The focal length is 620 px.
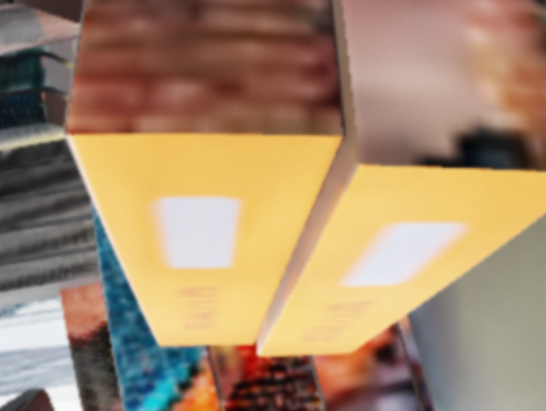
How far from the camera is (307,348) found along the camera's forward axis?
16.8cm

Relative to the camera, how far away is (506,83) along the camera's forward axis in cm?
6.7

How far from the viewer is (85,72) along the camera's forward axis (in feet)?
0.206

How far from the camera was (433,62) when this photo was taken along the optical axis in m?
0.067

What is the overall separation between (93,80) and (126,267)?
4.7cm

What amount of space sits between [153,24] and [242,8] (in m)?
0.010

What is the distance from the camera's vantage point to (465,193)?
6.8 centimetres

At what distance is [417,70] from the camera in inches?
2.60

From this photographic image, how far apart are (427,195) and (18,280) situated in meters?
0.353

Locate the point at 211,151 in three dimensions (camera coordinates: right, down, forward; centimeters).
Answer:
(-0.6, -0.6, 6.5)

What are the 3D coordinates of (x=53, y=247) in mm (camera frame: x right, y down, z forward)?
(-141, 26, 381)

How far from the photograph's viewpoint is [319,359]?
18.9cm

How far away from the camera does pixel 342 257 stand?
0.089 metres

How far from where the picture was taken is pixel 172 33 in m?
0.066

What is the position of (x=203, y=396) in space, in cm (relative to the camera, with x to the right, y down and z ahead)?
(-2.1, 5.6, 17.6)

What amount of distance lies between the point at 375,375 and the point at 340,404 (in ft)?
0.048

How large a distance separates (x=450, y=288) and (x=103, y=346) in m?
0.283
